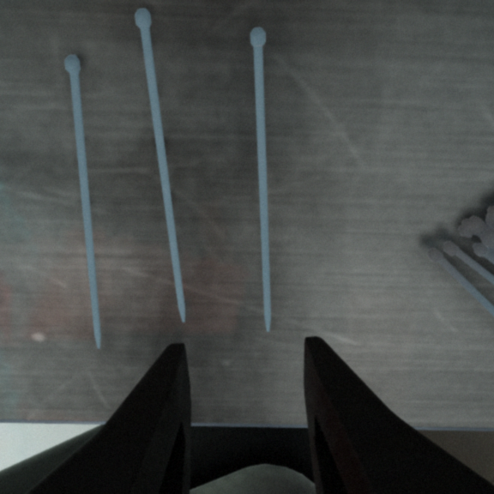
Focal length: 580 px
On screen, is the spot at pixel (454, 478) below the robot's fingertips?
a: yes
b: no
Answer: a
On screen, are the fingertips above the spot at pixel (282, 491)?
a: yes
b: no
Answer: a
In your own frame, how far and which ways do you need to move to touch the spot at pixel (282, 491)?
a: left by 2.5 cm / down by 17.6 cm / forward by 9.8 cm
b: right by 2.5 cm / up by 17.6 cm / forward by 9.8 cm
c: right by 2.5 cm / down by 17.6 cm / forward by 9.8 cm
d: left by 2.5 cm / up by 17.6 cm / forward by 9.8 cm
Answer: c
